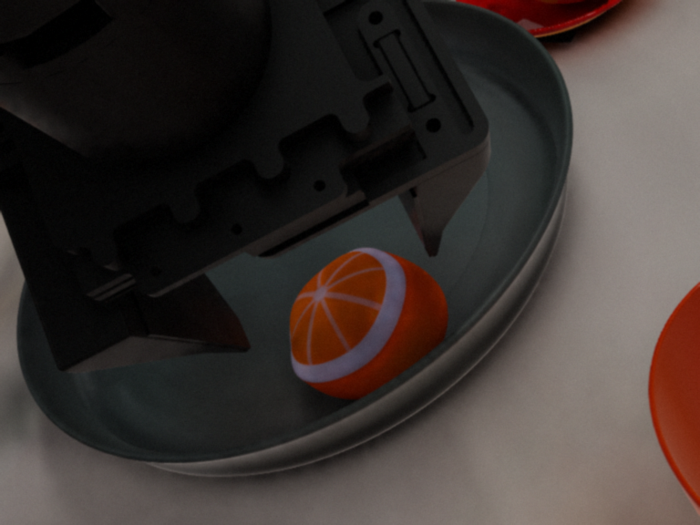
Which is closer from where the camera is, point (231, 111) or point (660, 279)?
point (231, 111)

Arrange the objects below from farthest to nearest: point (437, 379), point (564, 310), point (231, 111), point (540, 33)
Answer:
point (540, 33) → point (564, 310) → point (437, 379) → point (231, 111)

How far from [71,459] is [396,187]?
221 mm

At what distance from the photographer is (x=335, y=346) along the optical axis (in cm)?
25.0

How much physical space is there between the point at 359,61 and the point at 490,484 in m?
0.139

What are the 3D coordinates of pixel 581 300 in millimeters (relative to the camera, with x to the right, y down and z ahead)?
(81, 13, 276)

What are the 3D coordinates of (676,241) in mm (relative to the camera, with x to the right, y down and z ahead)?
(114, -7, 276)

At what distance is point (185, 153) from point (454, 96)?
0.061m

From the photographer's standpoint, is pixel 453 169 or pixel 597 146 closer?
pixel 453 169

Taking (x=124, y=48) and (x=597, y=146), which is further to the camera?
(x=597, y=146)

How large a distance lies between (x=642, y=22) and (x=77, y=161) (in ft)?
0.927

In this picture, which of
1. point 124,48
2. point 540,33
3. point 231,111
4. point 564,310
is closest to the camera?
point 124,48

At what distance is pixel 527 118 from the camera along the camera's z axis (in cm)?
33.5

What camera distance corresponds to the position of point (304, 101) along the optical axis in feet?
0.537

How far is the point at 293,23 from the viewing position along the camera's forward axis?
0.167 meters

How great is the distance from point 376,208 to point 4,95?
220 mm

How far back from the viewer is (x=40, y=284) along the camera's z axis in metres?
0.195

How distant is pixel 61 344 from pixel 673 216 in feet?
0.692

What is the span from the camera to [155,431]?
12.09 inches

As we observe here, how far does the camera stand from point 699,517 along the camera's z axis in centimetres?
21.6

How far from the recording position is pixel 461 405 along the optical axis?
0.269m

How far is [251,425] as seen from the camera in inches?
11.42

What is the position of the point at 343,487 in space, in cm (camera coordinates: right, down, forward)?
(-0.2, 7.6, 26.7)
